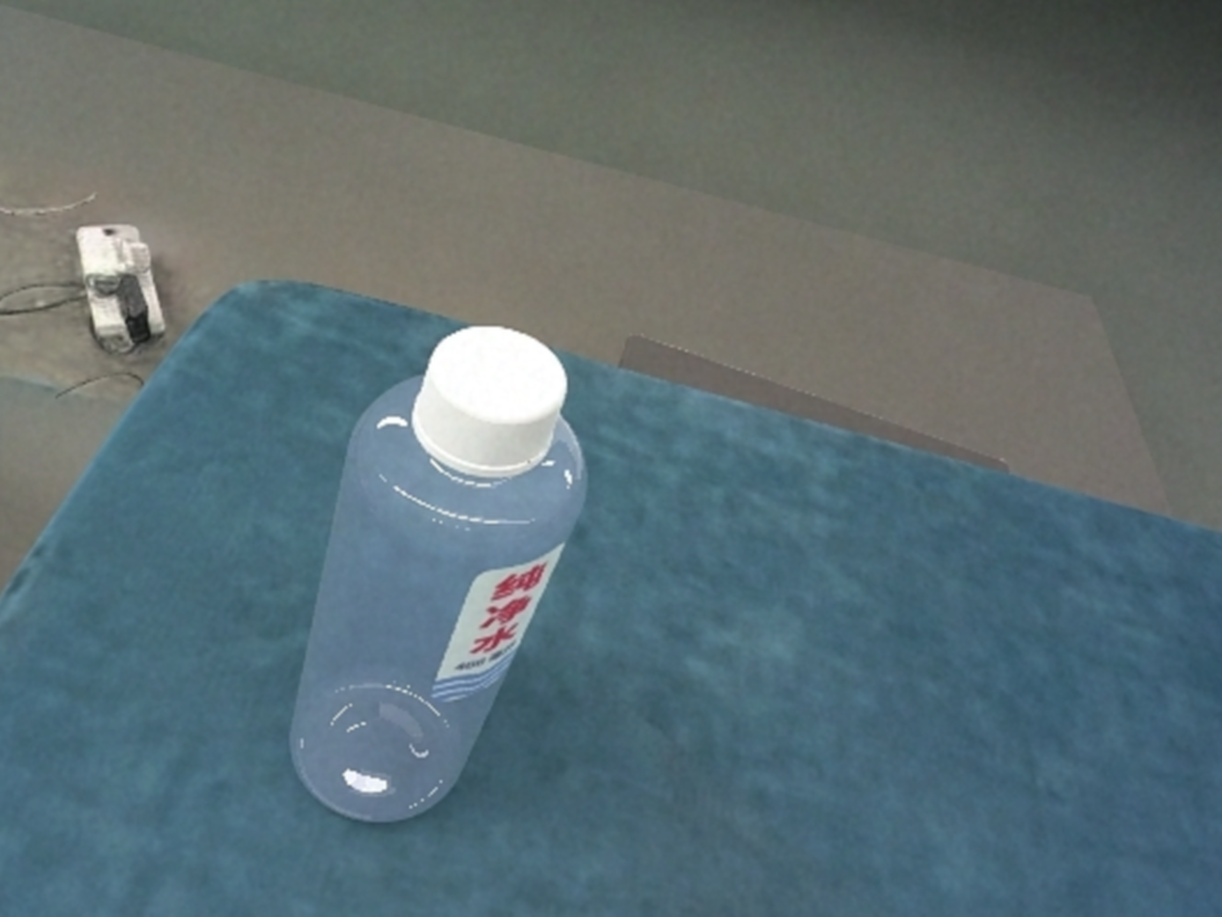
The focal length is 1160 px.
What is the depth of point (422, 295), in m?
1.824
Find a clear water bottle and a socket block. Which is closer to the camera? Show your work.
Clear water bottle: at (438, 642), depth ~ 27.9 cm
Socket block: at (130, 304), depth ~ 157.7 cm
Compare the depths: 27.9 < 157.7
Answer: clear water bottle
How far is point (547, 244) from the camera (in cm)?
200.0
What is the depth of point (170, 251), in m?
1.762
